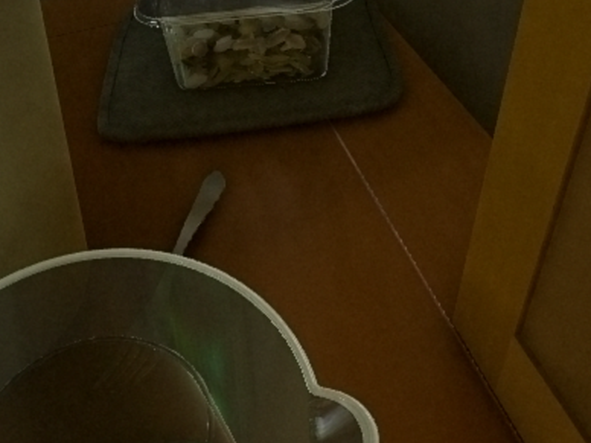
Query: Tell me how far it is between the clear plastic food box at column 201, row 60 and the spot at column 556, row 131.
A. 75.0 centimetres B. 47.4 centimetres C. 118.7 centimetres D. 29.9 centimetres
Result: D.
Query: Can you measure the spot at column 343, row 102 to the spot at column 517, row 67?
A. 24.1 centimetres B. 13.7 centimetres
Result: A.
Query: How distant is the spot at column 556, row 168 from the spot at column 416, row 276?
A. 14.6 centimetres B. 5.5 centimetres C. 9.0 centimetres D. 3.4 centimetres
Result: A.
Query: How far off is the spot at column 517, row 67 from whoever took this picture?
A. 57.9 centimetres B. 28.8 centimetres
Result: B.
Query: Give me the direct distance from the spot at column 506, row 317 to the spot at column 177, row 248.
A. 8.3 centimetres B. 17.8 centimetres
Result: B.
